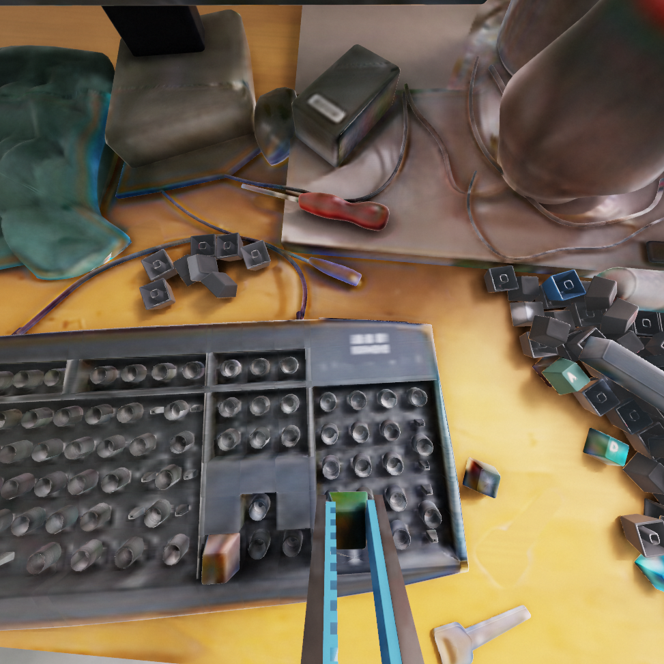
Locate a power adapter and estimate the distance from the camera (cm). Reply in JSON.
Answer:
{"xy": [325, 116], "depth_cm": 14.4}

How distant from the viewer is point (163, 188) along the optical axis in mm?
171

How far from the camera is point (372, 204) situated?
0.14 metres

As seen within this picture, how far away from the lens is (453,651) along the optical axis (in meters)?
0.14

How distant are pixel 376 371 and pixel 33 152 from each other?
0.910 ft

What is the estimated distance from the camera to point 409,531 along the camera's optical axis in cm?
13.7

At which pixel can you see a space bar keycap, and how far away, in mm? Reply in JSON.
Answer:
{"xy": [641, 384], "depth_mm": 131}

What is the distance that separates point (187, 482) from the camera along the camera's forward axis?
0.455 feet

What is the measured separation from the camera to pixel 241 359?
0.487ft

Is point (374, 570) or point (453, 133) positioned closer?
point (374, 570)

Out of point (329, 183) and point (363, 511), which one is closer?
point (363, 511)

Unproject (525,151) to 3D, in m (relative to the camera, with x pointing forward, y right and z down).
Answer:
(0.129, 0.116, -0.109)

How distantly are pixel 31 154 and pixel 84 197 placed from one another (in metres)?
0.03

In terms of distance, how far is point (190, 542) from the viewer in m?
0.14

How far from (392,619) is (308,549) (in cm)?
9.1

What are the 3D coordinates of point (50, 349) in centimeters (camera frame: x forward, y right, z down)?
(13.8, -17.6, 1.0)

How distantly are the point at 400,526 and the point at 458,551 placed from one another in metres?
0.03

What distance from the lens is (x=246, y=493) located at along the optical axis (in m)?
0.13
